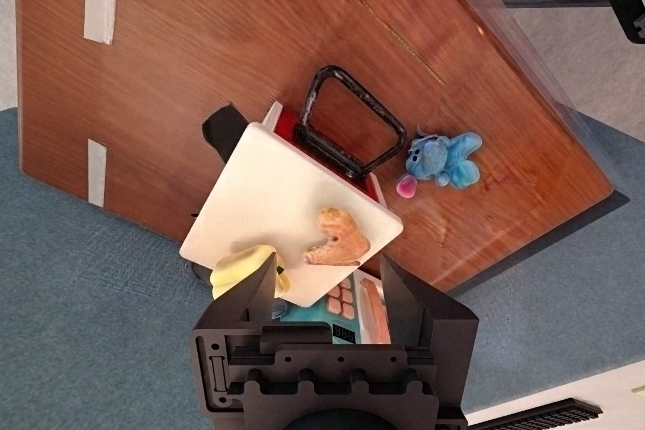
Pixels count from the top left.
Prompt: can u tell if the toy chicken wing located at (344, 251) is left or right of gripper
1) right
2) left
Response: 1

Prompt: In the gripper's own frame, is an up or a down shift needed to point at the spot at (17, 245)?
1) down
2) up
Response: 1

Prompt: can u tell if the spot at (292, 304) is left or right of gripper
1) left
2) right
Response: 1

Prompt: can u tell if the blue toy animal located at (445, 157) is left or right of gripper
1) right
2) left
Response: 1

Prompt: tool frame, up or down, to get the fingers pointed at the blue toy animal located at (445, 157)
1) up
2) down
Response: 1

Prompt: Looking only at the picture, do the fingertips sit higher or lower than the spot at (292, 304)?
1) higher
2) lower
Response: 1

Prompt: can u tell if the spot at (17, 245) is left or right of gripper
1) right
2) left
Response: 2

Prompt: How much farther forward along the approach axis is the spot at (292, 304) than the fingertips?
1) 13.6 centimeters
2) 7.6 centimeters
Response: 1

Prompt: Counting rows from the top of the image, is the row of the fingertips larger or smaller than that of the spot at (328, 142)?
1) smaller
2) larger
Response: 2

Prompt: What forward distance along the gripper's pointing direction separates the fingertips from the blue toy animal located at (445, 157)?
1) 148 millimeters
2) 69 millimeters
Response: 2

